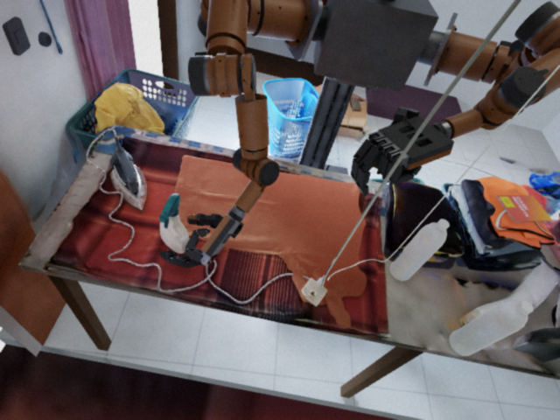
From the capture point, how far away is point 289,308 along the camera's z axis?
103.1 cm

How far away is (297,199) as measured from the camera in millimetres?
1303

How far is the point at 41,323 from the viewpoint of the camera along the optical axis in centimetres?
154.3

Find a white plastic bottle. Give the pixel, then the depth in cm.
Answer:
(429, 241), 101.1 cm

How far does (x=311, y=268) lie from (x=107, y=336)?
107.1cm

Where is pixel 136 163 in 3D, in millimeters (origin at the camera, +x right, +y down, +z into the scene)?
(-527, -172, 1278)

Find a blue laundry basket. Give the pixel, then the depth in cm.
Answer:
(281,88), 267.3 cm

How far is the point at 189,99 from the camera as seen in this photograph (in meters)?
1.840

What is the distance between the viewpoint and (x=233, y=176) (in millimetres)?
1324

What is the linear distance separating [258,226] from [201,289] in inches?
11.65

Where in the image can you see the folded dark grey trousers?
(473, 206)

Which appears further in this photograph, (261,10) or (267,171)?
(261,10)

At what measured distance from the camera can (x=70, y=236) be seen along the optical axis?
1.043 m

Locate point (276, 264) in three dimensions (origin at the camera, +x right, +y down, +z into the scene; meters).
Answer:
(-0.010, 0.177, 1.122)

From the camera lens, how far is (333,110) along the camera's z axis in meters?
1.694

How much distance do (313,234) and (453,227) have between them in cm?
51.3

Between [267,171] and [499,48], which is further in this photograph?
[499,48]

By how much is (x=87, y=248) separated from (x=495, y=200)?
134.8 centimetres

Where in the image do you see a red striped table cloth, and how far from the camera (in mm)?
[287,304], 1037 mm

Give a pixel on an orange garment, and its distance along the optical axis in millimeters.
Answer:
[503, 220], 1150 millimeters

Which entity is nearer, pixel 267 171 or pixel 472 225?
pixel 267 171

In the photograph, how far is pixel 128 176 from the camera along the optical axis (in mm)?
1113
